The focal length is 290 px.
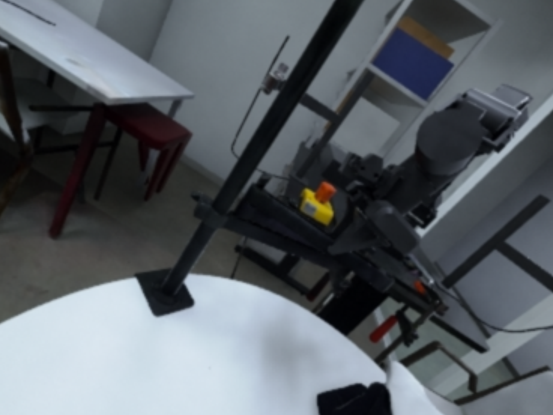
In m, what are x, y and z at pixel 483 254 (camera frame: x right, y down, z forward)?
(0.581, 0.132, 0.853)

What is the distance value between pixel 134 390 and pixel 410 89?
1.668 meters

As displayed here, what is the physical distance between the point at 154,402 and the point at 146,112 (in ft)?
4.257

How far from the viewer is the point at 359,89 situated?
85.4 centimetres

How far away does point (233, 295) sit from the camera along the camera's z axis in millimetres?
570

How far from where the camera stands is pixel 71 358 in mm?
331

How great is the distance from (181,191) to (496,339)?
6.616 ft

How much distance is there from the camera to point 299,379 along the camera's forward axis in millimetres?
505

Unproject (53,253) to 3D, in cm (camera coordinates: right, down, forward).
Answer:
(-94.1, 19.1, 116.8)

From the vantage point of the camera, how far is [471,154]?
0.287 m

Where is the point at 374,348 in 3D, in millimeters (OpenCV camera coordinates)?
(645, 927, 1981)

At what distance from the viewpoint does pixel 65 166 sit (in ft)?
5.283

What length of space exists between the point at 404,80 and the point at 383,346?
169.0 cm

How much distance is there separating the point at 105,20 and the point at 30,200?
110.6 cm

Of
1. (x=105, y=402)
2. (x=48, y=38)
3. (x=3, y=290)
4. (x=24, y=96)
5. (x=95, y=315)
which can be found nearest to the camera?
(x=105, y=402)

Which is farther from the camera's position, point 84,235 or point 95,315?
point 84,235

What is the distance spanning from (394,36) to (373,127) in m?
0.441

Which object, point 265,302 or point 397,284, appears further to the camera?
point 397,284

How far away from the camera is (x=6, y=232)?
3.670 feet

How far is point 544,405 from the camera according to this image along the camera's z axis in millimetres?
1076

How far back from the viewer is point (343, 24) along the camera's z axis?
304 mm

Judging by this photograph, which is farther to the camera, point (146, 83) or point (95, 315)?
point (146, 83)

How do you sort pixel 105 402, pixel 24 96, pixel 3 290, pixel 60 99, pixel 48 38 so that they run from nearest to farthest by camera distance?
pixel 105 402 → pixel 3 290 → pixel 48 38 → pixel 24 96 → pixel 60 99
